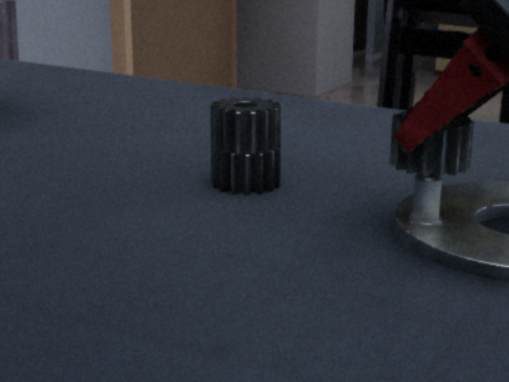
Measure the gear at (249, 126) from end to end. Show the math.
True size ≈ 4.2 cm
Opposite edges: (211, 126), (280, 126)
Apparent size = 280 − 211 = 69 px
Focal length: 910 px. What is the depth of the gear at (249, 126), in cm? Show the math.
Distance from the camera = focal length × true size / apparent size = 910 × 4.2 / 69 = 55.4 cm
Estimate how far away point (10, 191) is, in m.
0.53
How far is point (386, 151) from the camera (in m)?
0.64
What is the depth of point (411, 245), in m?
0.47
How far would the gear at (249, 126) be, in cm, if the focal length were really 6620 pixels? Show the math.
Distance from the camera = focal length × true size / apparent size = 6620 × 4.2 / 69 = 403.0 cm
